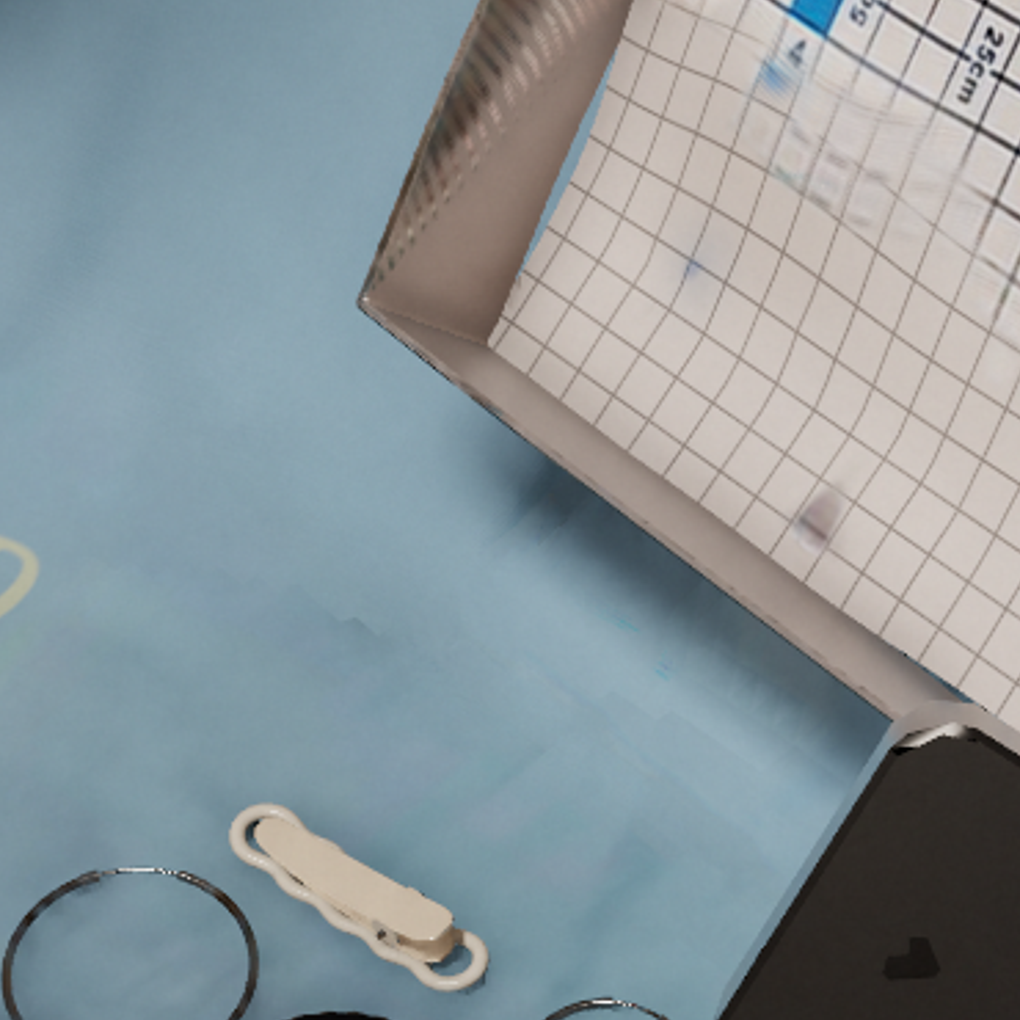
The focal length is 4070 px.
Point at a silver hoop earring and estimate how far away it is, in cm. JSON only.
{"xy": [9, 1002], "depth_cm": 72.9}
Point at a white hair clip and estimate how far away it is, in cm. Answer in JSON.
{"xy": [425, 924], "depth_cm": 73.6}
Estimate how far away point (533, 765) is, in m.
0.778
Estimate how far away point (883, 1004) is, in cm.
40.4
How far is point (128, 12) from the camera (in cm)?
84.8
